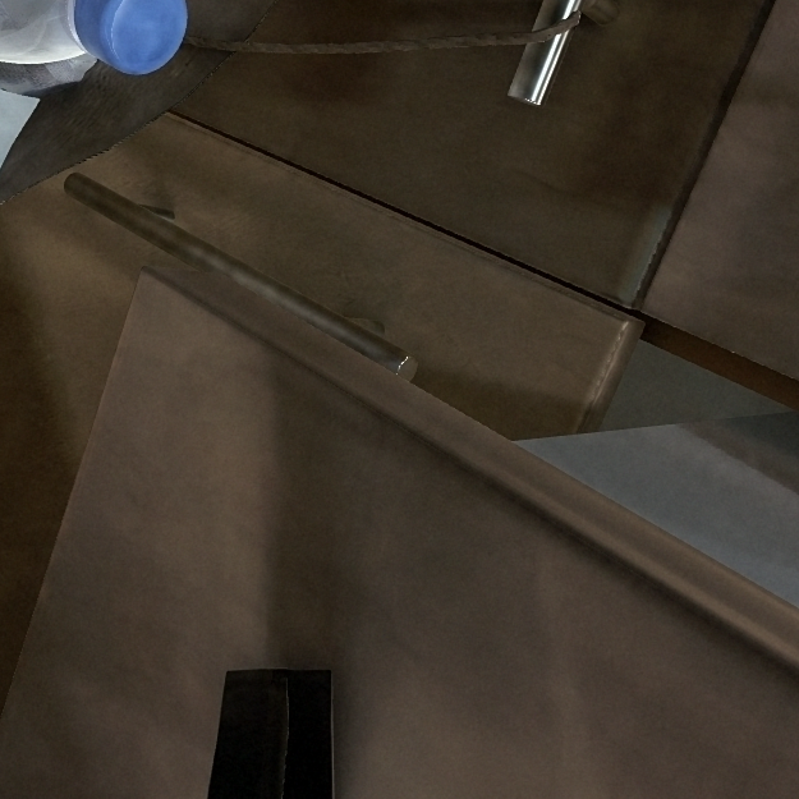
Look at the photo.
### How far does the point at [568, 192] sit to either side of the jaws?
right: 8.5 centimetres

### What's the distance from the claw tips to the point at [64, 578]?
about 5.3 centimetres

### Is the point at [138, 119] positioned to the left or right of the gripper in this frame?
left

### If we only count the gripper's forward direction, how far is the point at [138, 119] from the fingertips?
about 26.6 centimetres

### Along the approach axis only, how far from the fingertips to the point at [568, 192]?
about 21.4 centimetres

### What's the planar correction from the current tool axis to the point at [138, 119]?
left: 6.7 centimetres; up: 6.7 centimetres

